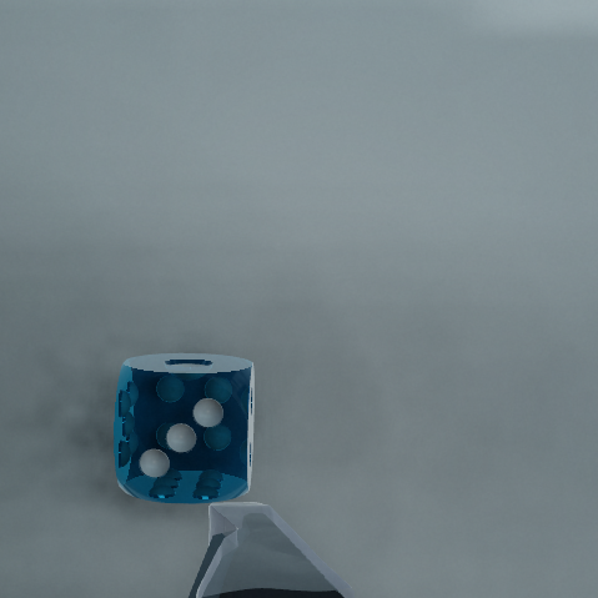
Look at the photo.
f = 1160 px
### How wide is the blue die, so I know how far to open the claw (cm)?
Approx. 1.2 centimeters

